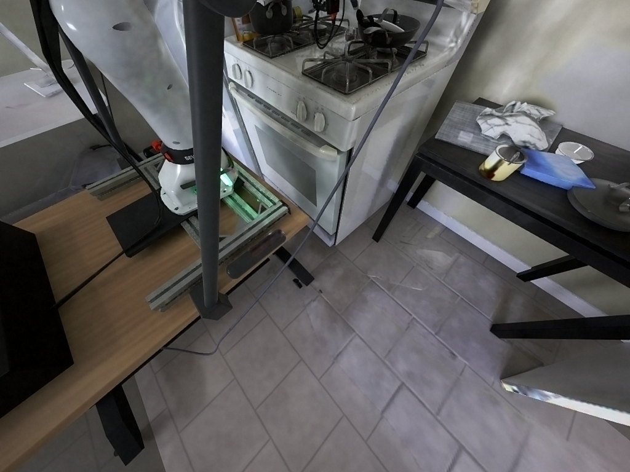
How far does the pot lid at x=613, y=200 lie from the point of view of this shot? 0.515 m
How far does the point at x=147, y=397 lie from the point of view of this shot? 0.921 m
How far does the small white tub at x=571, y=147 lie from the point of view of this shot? 0.651 m
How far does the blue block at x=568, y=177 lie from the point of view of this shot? 0.562 m
